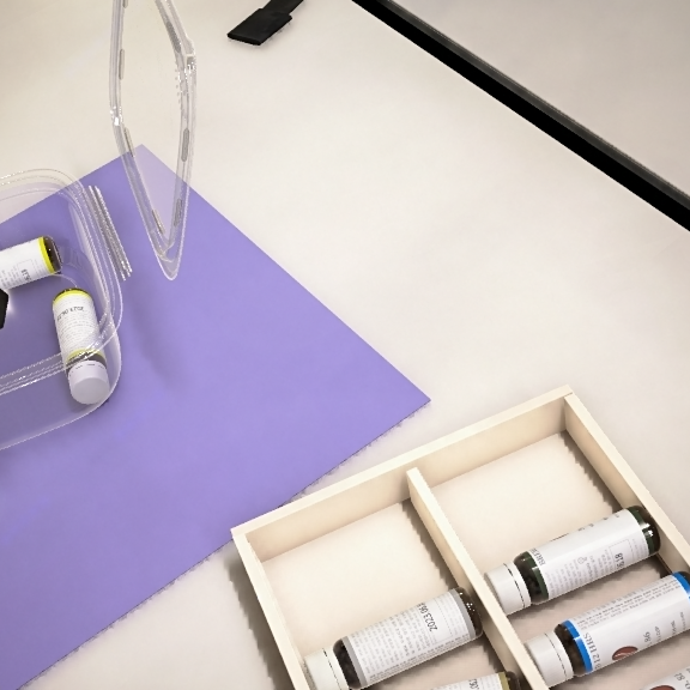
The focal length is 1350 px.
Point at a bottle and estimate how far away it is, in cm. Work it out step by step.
Location: (387, 639)
Endpoints: (340, 668), (476, 608)
Size in the image = sqrt((476 - 340)**2 + (668 - 608)**2) = 149 px
Real size ~ 6.5 cm
Depth = focal length * real size / size in the image = 1350 * 6.5 / 149 = 58.9 cm
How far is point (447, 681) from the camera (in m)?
0.593
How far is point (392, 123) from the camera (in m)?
0.882
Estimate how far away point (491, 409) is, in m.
0.697
